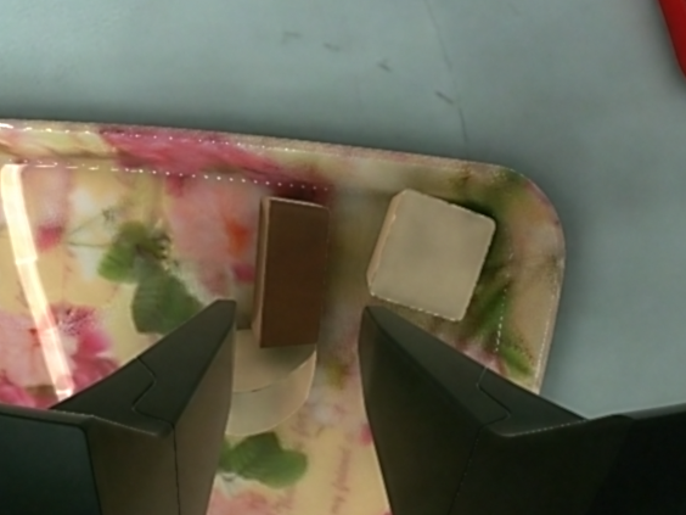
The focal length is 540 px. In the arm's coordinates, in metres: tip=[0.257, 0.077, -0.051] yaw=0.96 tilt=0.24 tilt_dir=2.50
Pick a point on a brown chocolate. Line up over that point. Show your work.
Brown chocolate: at (298, 294)
Spot straight below the gripper: (293, 309)
Offset right in the image ≈ 0.001 m
Offset up in the image ≈ 0.003 m
Image right, in the arm's axes = (cos(yaw), sin(yaw)) = (cos(0.96), sin(0.96)) = (0.574, 0.819)
Image up, in the arm's axes = (-sin(yaw), cos(yaw)) = (-0.819, 0.574)
Move = offset right × image right + offset up × image up = 0.001 × (0.574, 0.819) + 0.003 × (-0.819, 0.574) = (-0.002, 0.003) m
New position = tip + move = (0.257, 0.077) + (-0.002, 0.003) = (0.255, 0.080) m
Length of the move = √((-0.002)² + 0.003²) = 0.004 m
Lined up before moving (within 0.02 m)? 0.004 < 0.02, so yes
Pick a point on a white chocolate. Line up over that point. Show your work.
White chocolate: at (448, 241)
Spot straight below the gripper: (293, 309)
Offset right in the image ≈ 0.039 m
Offset up in the image ≈ 0.016 m
Image right, in the arm's axes = (cos(yaw), sin(yaw)) = (cos(0.96), sin(0.96)) = (0.574, 0.819)
Image up, in the arm's axes = (-sin(yaw), cos(yaw)) = (-0.819, 0.574)
Move = offset right × image right + offset up × image up = 0.039 × (0.574, 0.819) + 0.016 × (-0.819, 0.574) = (0.009, 0.041) m
New position = tip + move = (0.257, 0.077) + (0.009, 0.041) = (0.266, 0.118) m
Length of the move = √(0.009² + 0.041²) = 0.042 m
Lined up before moving (within 0.02 m)? 0.042 ≥ 0.02, so no
